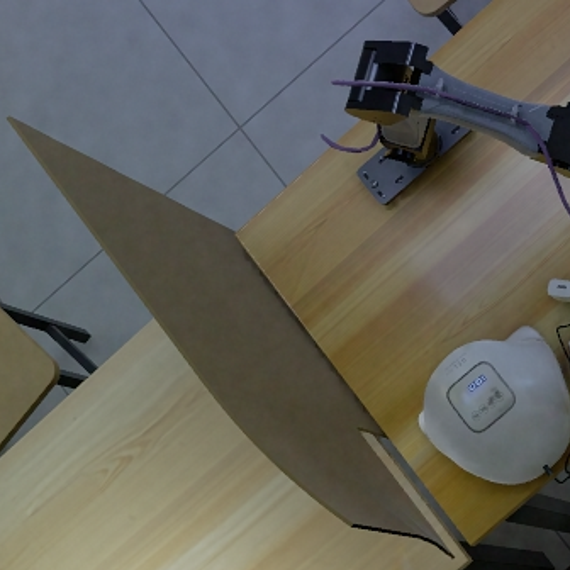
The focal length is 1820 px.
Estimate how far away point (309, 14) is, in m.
3.56
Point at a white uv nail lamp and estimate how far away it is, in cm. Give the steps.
Location: (484, 399)
Edges: (473, 341), (517, 483)
Size in the image = sqrt((517 - 473)**2 + (483 - 341)**2) = 149 px
Actual size ~ 21.0 cm
Distance = focal length * actual size / size in the image = 1820 * 21.0 / 149 = 256.5 cm
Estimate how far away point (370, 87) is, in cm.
226.8
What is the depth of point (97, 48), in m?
3.67
